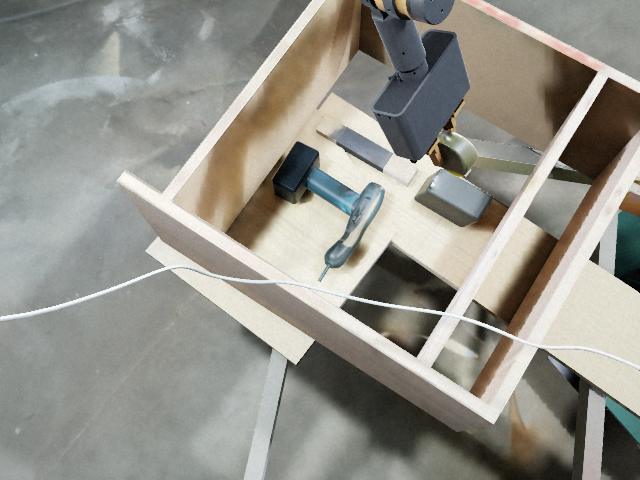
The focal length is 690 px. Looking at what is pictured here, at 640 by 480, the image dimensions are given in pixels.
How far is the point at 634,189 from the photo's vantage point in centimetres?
130.7

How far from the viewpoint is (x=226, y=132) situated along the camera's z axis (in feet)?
3.30

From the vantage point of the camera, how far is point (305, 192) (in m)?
1.27

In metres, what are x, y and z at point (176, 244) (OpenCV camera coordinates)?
(-0.243, 0.008, 1.170)

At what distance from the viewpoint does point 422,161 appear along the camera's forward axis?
129.0 cm

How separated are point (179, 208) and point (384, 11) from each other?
0.40m

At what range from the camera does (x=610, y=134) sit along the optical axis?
3.692ft

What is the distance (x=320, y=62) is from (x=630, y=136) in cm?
52.4

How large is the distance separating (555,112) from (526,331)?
0.42m

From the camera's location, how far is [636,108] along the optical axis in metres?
1.04

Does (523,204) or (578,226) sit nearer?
(523,204)

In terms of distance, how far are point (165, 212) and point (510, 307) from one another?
615mm

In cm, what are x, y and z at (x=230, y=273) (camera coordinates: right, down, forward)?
(-14.1, 5.3, 109.0)

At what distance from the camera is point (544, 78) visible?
3.620 feet

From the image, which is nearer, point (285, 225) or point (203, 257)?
point (203, 257)

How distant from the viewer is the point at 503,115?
125.8cm

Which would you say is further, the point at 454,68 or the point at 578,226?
the point at 578,226
